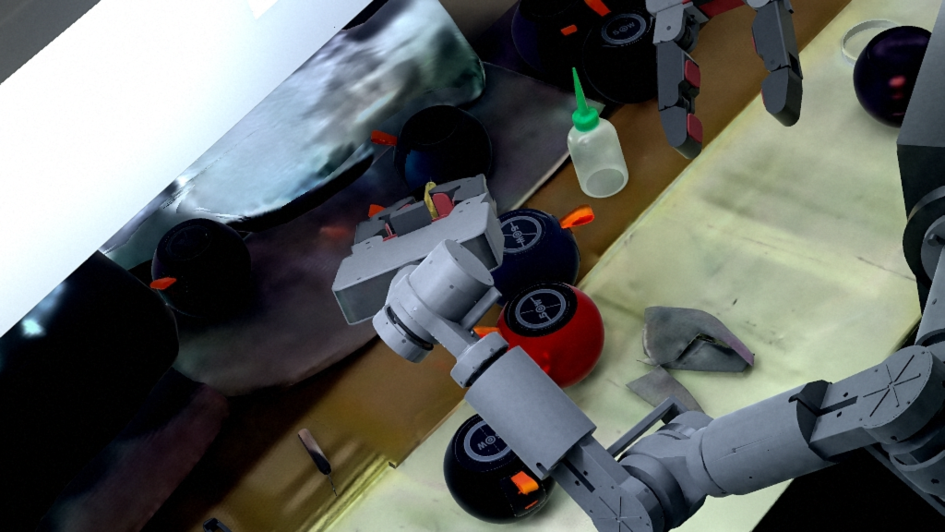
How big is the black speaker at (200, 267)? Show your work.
Real size ≈ 13.0 cm
Edge pixels: (155, 252), (249, 283)
Size in the image = √((249 − 155)² + (283 − 252)²) = 99 px
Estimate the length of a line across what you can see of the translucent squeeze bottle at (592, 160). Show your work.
Real size ≈ 6.5 cm
Edge pixels: (574, 166), (621, 151)
Size in the image = √((621 − 574)² + (166 − 151)²) = 49 px
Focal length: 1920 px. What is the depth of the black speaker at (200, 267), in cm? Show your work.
Distance = focal length × real size / size in the image = 1920 × 13.0 / 99 = 252.1 cm
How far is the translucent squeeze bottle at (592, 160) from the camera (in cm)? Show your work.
Distance = focal length × real size / size in the image = 1920 × 6.5 / 49 = 254.7 cm
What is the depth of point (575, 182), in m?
2.556
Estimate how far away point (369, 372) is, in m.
2.413
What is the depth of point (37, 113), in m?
1.665
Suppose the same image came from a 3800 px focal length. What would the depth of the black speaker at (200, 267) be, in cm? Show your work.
Distance = focal length × real size / size in the image = 3800 × 13.0 / 99 = 499.0 cm
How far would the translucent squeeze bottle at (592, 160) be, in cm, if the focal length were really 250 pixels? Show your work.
Distance = focal length × real size / size in the image = 250 × 6.5 / 49 = 33.2 cm
